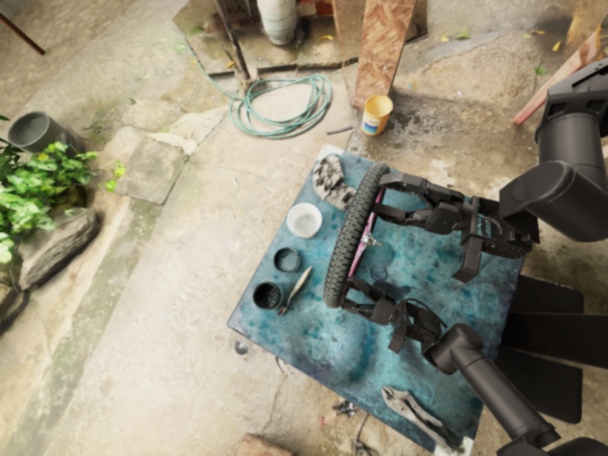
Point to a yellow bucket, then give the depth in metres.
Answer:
[376, 106], 1.705 metres

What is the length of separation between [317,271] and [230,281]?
0.893 m

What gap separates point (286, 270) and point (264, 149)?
3.994 ft

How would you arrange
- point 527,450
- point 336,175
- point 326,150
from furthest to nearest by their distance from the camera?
point 326,150 → point 336,175 → point 527,450

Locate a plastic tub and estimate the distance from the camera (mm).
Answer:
(303, 226), 880 mm

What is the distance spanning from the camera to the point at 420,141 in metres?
1.723

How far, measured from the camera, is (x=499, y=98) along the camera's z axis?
1.753m

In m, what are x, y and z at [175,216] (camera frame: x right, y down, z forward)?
(-0.911, -0.081, 1.698)

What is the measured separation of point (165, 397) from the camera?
1.385 meters

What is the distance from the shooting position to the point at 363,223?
0.461 meters

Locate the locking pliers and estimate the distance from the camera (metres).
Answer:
(397,394), 0.677 metres

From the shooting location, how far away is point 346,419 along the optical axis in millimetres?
1271

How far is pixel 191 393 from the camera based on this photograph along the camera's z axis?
1379 mm

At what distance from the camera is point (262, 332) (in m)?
0.782

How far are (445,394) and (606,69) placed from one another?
2.626ft

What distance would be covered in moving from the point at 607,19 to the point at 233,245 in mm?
2070

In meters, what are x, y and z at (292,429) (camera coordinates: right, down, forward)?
(-0.062, 1.083, 1.289)

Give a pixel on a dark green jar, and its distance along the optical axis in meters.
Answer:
(269,298), 0.781 meters

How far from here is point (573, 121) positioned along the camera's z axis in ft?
1.349

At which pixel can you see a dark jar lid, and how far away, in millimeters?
(283,264), 845 millimeters

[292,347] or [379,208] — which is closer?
[379,208]

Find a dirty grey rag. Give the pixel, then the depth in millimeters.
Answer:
(328, 172), 907 millimeters

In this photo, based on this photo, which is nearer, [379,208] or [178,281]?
[379,208]
